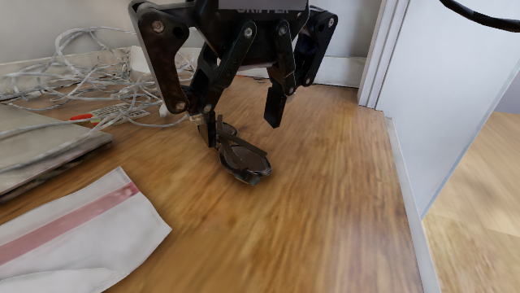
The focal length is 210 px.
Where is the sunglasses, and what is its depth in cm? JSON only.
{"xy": [236, 158], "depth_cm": 18.8}
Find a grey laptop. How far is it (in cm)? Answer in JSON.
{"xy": [50, 168], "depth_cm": 18.4}
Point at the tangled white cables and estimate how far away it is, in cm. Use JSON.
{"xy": [31, 95], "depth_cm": 36.3}
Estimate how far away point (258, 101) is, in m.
0.36
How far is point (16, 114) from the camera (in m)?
0.28
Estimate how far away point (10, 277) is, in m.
0.10
